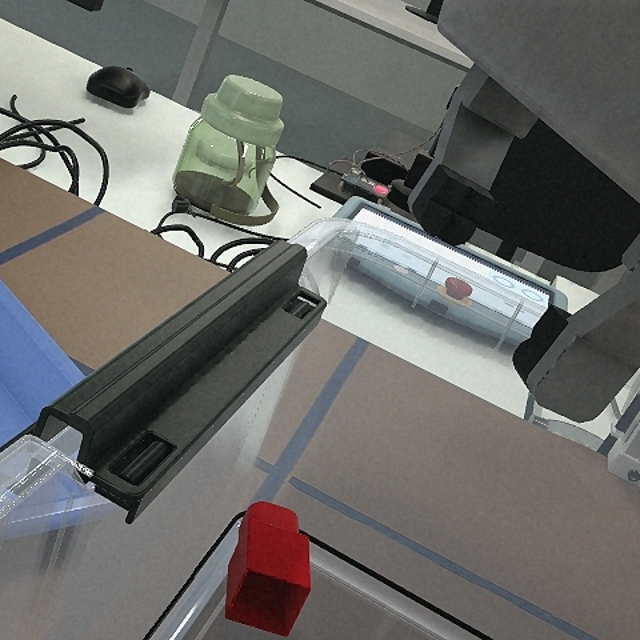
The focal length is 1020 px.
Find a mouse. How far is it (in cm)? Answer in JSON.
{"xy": [103, 83], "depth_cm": 136.6}
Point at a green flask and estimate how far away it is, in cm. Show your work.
Position in the image: (240, 151)
Endpoints: (216, 217), (264, 85)
Size in the image = √((264 - 216)² + (217 - 85)²) = 140 px
Actual size ≈ 15.7 cm
Depth = focal length · actual size / size in the image = 1020 · 15.7 / 140 = 114.4 cm
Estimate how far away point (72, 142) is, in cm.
120.5
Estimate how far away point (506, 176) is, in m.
2.078
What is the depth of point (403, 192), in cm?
141.5
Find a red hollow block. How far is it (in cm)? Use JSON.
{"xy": [278, 543], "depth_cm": 48.0}
